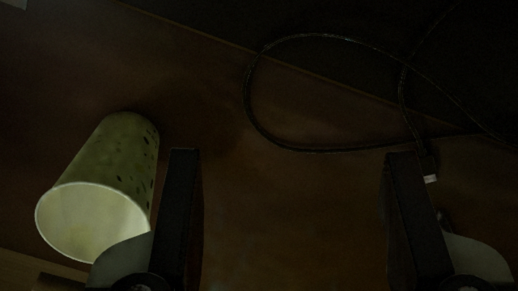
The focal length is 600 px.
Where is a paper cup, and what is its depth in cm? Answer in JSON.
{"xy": [119, 177], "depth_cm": 44.8}
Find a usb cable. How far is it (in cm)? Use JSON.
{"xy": [427, 160], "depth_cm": 52.8}
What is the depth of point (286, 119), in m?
0.525
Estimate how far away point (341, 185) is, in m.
0.567
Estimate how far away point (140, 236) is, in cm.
12.3
